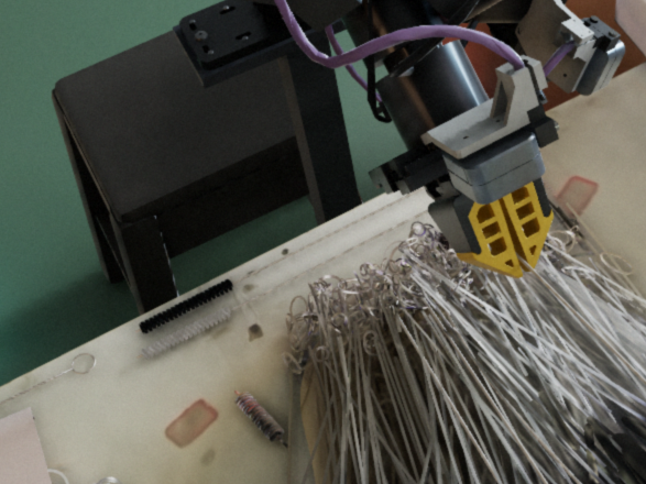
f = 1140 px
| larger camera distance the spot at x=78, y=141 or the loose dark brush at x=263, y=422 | The spot at x=78, y=141. |
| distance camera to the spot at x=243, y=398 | 0.78 m. |
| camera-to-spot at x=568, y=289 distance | 0.75 m. |
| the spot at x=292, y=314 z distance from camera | 0.80 m. |
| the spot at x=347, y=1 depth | 0.63 m. |
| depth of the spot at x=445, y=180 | 0.68 m. |
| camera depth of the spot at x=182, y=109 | 1.38 m. |
